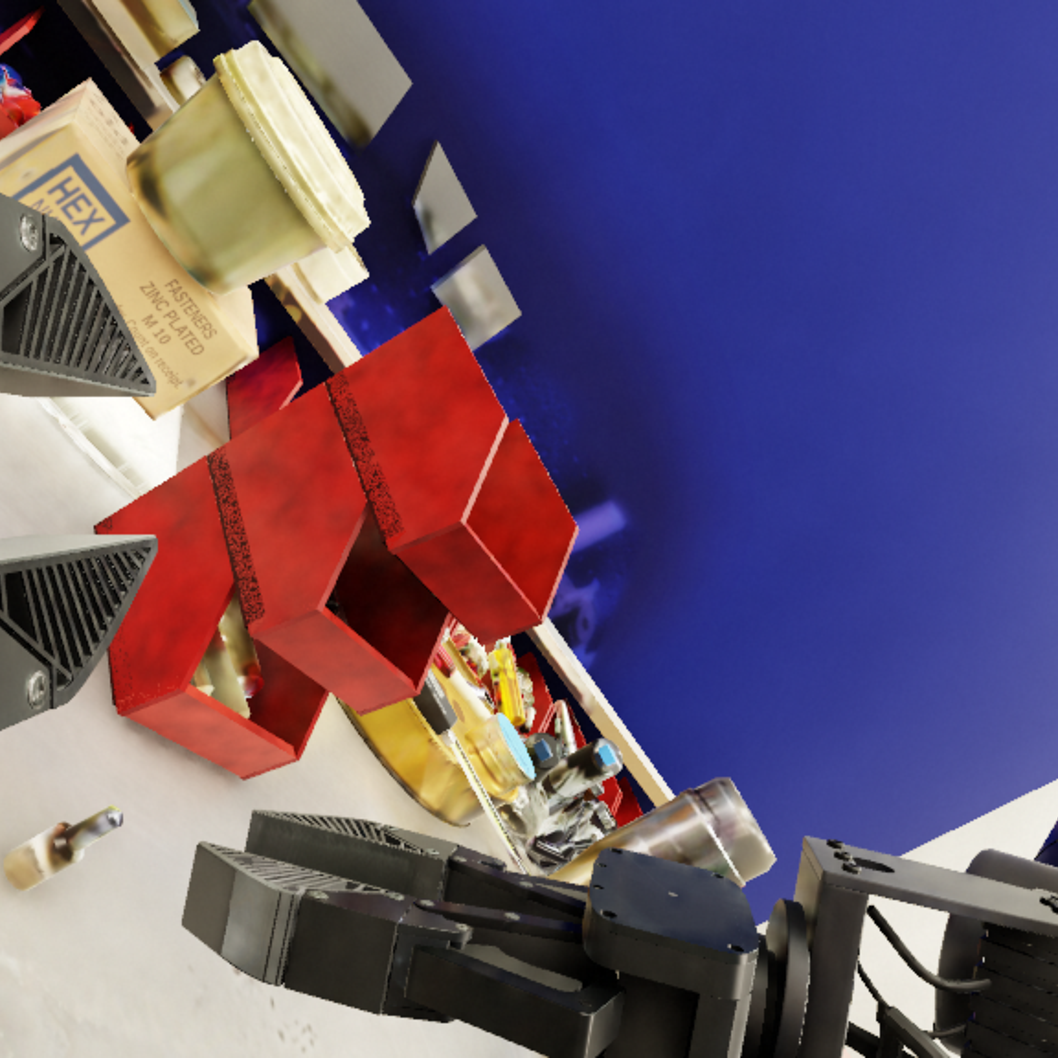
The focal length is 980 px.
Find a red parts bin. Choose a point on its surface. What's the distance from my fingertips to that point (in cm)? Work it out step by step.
Where the fingertips would meet: pixel (93, 466), depth ≈ 19.6 cm
Red parts bin: pixel (362, 649), depth ≈ 45.6 cm
Forward = object depth - fingertip depth = 45.6 - 19.6 = 26.0 cm
Right of the fingertips ≈ 3.3 cm
Down from the fingertips ≈ 6.9 cm
Straight-line distance = sqrt(forward^2 + right^2 + down^2) = sqrt(26.0^2 + 3.3^2 + 6.9^2) = 27.1 cm
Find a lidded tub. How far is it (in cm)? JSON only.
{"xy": [263, 230], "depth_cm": 56.4}
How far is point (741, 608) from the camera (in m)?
1.232
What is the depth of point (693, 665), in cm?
127.6
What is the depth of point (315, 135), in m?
0.547
